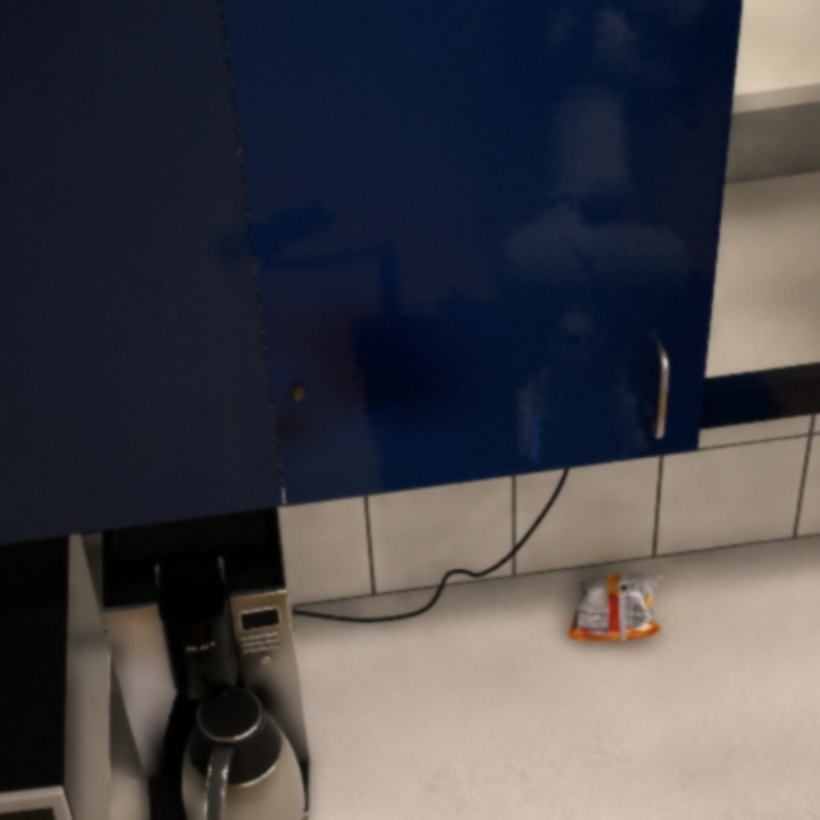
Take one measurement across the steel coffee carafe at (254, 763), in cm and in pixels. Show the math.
True size ~ 14.0 cm
Opposite edges: (184, 763), (298, 763)
Size in the image = 298 - 184 = 114 px
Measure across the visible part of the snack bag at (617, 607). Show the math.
True size ~ 9.9 cm
Opposite edges: (577, 607), (651, 607)
Size in the image = 651 - 577 = 74 px
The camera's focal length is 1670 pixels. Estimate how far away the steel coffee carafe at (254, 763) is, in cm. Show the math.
Depth = focal length * true size / size in the image = 1670 * 14.0 / 114 = 205.1 cm
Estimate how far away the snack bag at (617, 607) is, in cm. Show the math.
Depth = focal length * true size / size in the image = 1670 * 9.9 / 74 = 223.4 cm
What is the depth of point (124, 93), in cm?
140.4
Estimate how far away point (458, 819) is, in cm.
210.1
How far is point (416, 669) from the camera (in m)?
2.285
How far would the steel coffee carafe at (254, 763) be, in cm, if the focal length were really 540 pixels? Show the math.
Depth = focal length * true size / size in the image = 540 * 14.0 / 114 = 66.3 cm
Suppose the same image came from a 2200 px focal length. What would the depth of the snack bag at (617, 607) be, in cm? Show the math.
Depth = focal length * true size / size in the image = 2200 * 9.9 / 74 = 294.3 cm
